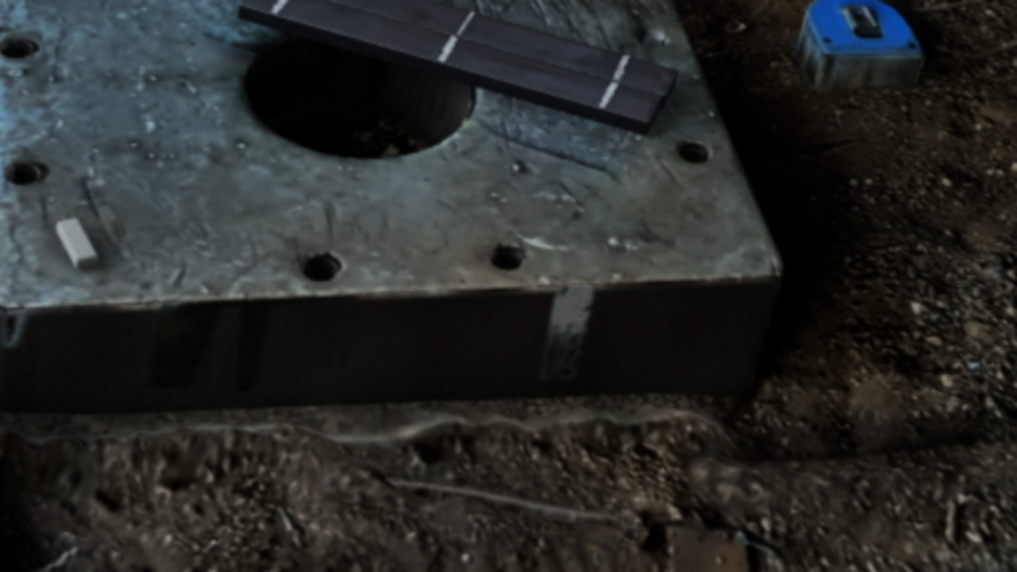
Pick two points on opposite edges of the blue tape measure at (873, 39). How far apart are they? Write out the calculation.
Actual size ~ 6.5 cm
Edges: (800, 39), (916, 39)
Size in the image = 916 - 800 = 116 px
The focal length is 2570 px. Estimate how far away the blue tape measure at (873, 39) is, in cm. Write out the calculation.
Depth = focal length * actual size / size in the image = 2570 * 6.5 / 116 = 144.0 cm
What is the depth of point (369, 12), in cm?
127.7
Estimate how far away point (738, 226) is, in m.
1.19
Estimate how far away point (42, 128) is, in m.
1.18
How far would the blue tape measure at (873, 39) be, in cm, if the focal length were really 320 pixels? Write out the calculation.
Depth = focal length * actual size / size in the image = 320 * 6.5 / 116 = 17.9 cm
